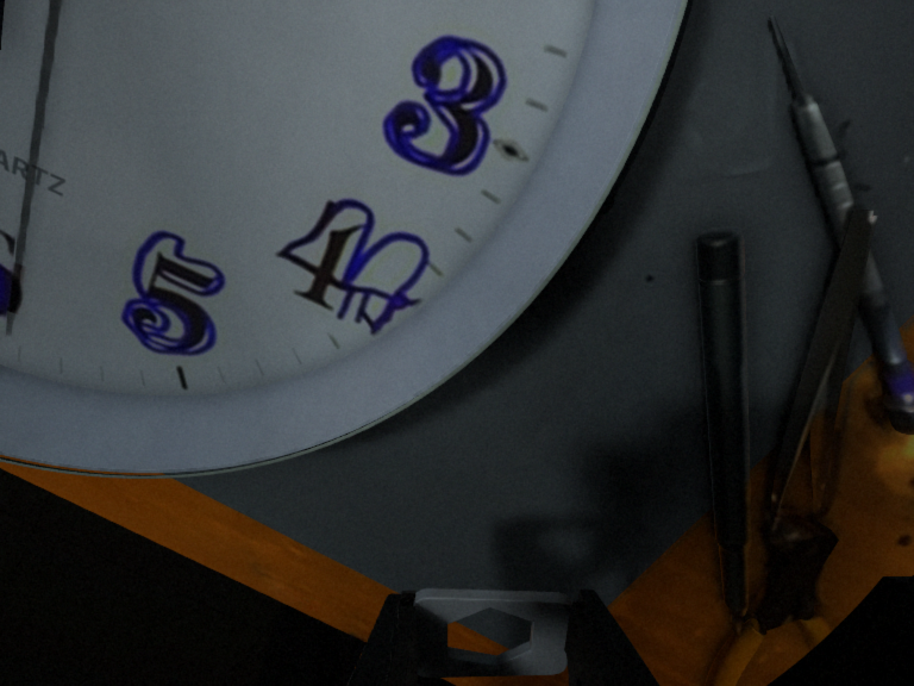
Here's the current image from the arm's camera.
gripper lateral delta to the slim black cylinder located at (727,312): 62 mm right.
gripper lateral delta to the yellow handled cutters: 104 mm right.
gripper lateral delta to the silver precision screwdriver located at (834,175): 83 mm right.
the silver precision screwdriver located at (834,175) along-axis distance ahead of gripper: 69 mm.
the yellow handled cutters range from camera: 178 mm.
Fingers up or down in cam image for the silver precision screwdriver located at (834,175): Up.
